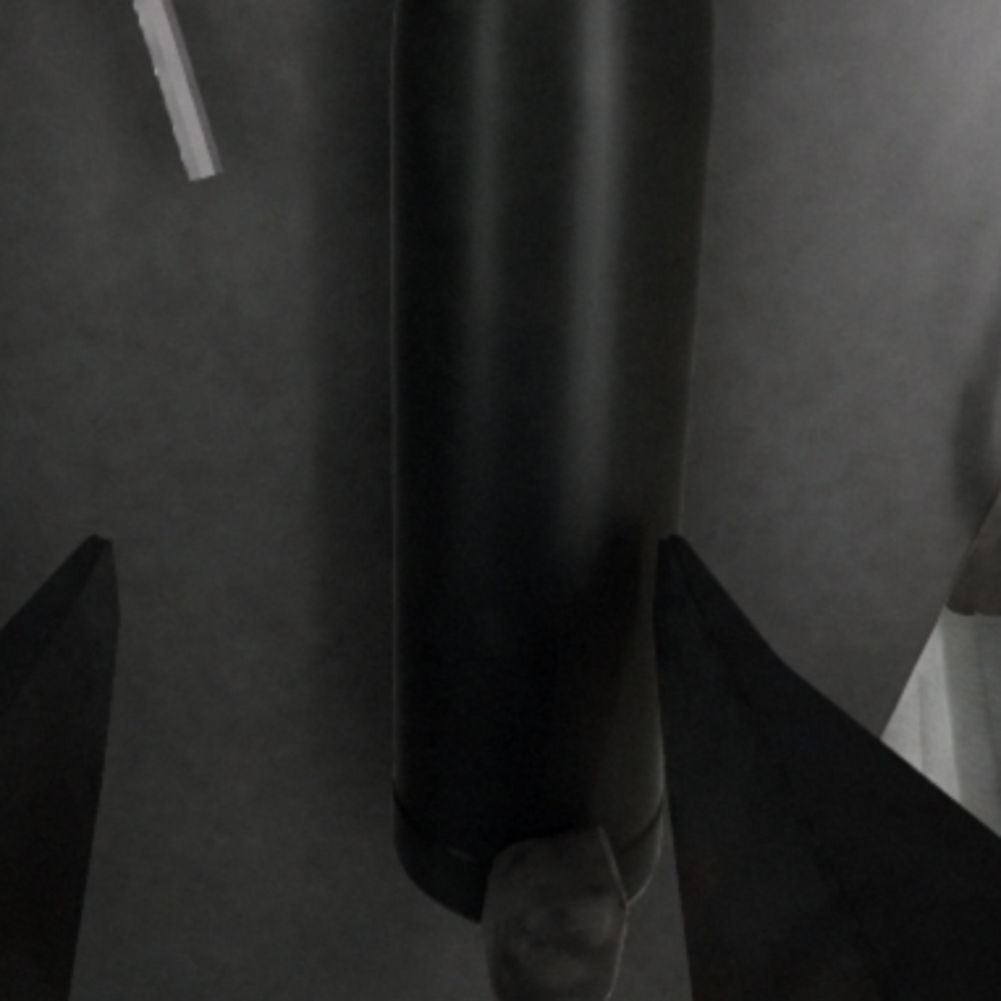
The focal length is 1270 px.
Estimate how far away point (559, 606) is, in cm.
15.7
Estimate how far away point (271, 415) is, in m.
0.194
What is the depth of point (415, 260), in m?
0.150
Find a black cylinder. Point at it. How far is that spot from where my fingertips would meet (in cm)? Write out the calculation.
Where the fingertips would meet: at (385, 580), depth ≈ 15.2 cm
Black cylinder: at (499, 805), depth ≈ 16.9 cm
Forward = object depth - fingertip depth = 16.9 - 15.2 = 1.7 cm
Right of the fingertips ≈ 1.4 cm
Down from the fingertips ≈ 3.2 cm
Straight-line distance = sqrt(forward^2 + right^2 + down^2) = sqrt(1.7^2 + 1.4^2 + 3.2^2) = 3.9 cm
